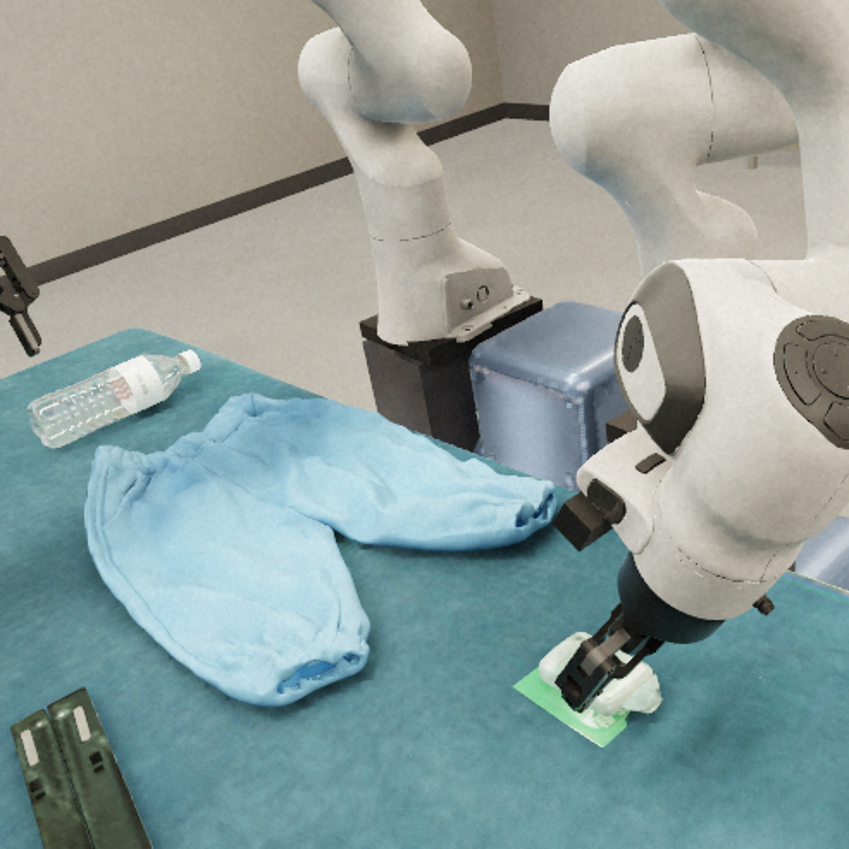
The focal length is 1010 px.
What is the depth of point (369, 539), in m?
0.975
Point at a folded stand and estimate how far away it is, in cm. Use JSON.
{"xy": [123, 842], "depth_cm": 69.0}
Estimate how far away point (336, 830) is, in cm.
69.5
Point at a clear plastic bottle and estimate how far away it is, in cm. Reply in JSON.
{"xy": [81, 415], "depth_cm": 125.1}
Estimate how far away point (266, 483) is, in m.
1.088
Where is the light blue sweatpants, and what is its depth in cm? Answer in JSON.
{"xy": [267, 632], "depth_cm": 84.1}
